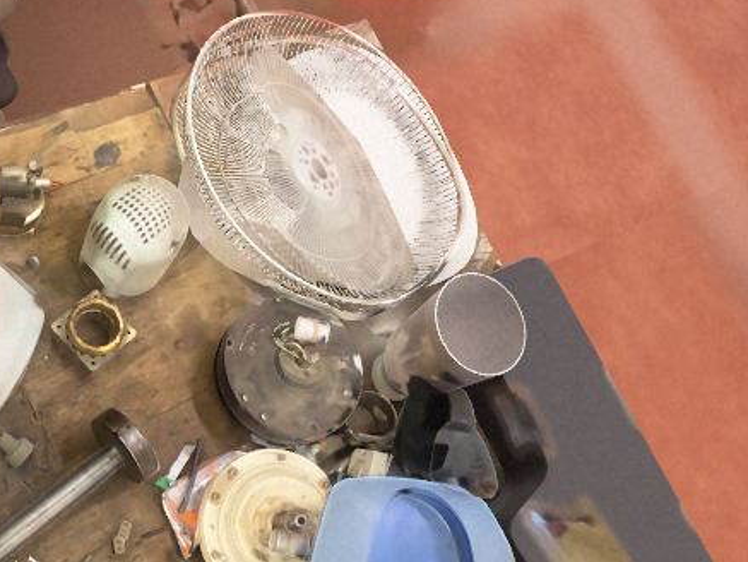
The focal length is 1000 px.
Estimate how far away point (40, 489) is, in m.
1.084
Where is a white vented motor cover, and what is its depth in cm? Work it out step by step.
Position in the image: (115, 251)
Endpoints: (94, 213), (172, 260)
Apparent size = √((172 − 94)² + (260 − 213)²) = 91 px
Actual size ≈ 10.2 cm
Distance from the camera = focal length × actual size / apparent size = 1000 × 10.2 / 91 = 112.1 cm
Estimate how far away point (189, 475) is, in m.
1.136
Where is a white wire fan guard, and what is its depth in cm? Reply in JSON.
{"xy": [291, 180], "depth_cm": 127.6}
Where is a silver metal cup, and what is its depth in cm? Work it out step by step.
Position in the image: (432, 353)
Endpoints: (416, 310), (480, 381)
Apparent size = √((480 − 416)² + (381 − 310)²) = 96 px
Actual size ≈ 11.0 cm
Distance from the camera = focal length × actual size / apparent size = 1000 × 11.0 / 96 = 114.6 cm
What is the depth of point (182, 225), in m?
1.097
